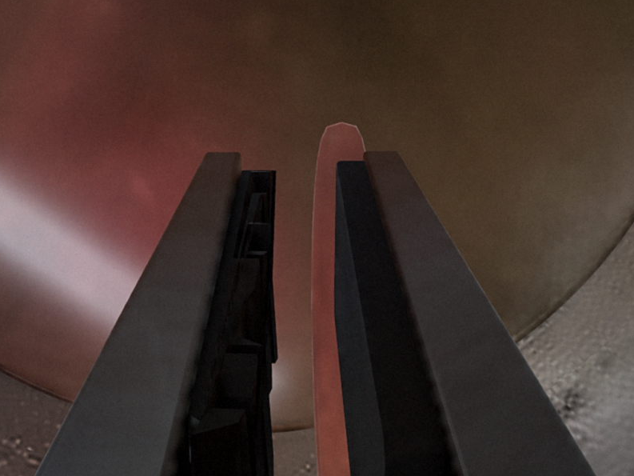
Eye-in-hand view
[request] For the log: distance between the spot at (349, 154) and the spot at (331, 265), in centimeters? Answer in JSON.
[reply] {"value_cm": 1.3}
[request] Which of the spot at (368, 72) and the spot at (331, 265) is at the greater distance from the camera? Answer in JSON.
[reply] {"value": "spot at (368, 72)"}
[request] The spot at (149, 127) — depth, in centimeters? Answer in JSON.
[reply] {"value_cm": 22.2}
[request] Range to the spot at (349, 154), in centimeters? Answer in JSON.
[reply] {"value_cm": 8.8}
